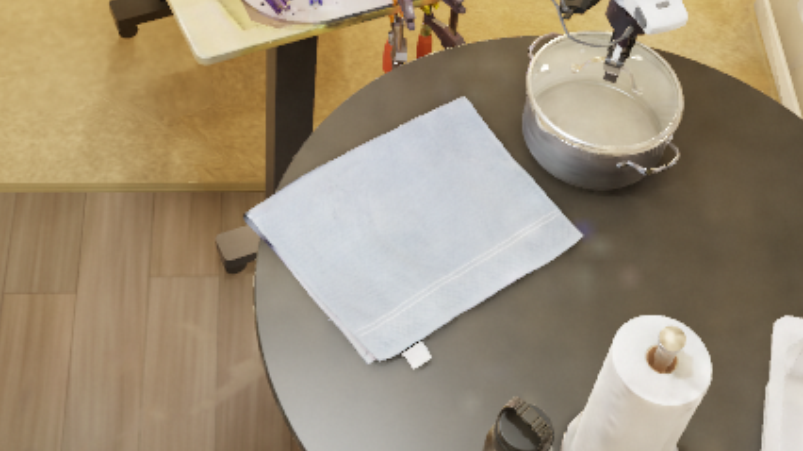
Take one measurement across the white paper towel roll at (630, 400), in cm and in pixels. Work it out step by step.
Real size ≈ 12.5 cm
Edges: (595, 383), (685, 428)
Size in pixels = √((685 − 595)² + (428 − 383)²) = 101 px
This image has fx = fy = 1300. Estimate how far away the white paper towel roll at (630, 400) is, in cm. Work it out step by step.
Depth = focal length × real size ÷ size in pixels = 1300 × 12.5 ÷ 101 = 160.9 cm
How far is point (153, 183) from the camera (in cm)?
297.3
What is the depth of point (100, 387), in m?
2.681
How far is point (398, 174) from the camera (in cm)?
210.0
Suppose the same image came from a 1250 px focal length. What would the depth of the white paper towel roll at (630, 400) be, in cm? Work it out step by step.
Depth = focal length × real size ÷ size in pixels = 1250 × 12.5 ÷ 101 = 154.7 cm
